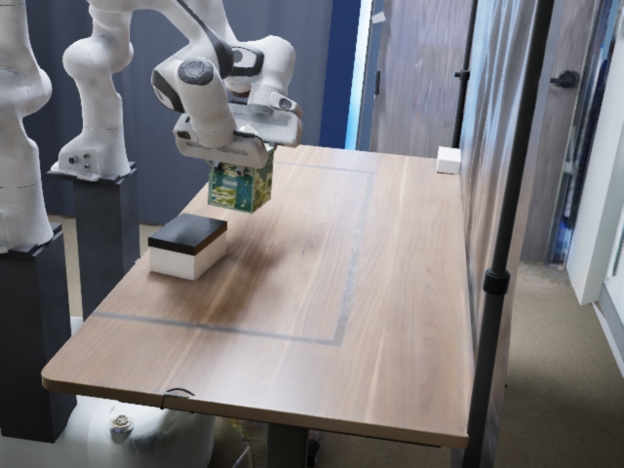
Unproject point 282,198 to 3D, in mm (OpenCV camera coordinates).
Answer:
(-83, -100, 2102)

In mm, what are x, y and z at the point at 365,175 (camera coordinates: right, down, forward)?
(165, -183, 2330)

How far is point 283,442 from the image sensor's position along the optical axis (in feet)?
4.205

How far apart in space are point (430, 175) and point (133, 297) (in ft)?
3.803

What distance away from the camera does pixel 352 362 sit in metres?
1.358

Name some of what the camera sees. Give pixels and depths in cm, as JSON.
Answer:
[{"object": "white power outlet box", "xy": [447, 160], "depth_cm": 236.4}, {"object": "black lid", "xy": [179, 232], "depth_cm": 164.4}]

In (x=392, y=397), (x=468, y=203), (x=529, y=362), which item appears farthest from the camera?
(x=529, y=362)

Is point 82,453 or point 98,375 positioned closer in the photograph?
point 98,375

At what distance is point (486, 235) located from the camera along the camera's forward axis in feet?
4.802

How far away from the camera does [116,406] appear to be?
2015 millimetres

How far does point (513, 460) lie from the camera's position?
8.049 ft

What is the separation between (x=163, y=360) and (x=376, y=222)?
2.687 feet

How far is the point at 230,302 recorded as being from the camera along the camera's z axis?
1.535 m

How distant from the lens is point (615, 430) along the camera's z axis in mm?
2627

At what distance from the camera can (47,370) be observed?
128.0 centimetres

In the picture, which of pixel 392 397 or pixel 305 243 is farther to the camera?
pixel 305 243

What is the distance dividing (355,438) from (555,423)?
72.3 cm

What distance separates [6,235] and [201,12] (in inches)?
27.66
